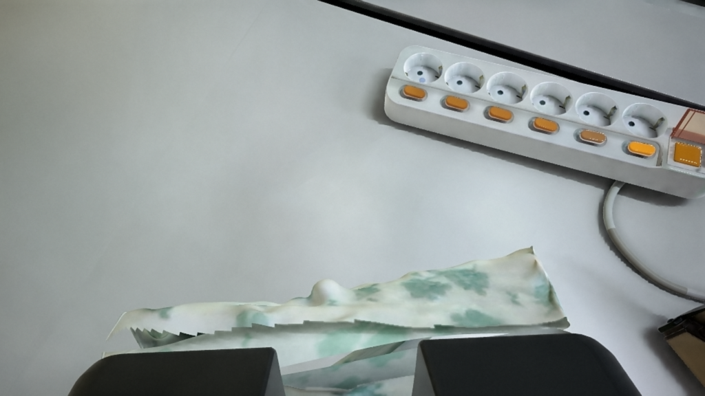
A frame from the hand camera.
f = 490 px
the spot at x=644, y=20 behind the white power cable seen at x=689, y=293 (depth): 14.9 centimetres
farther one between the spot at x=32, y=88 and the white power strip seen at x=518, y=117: the spot at x=32, y=88
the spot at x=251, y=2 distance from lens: 59.0 centimetres
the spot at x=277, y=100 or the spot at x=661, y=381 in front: the spot at x=661, y=381
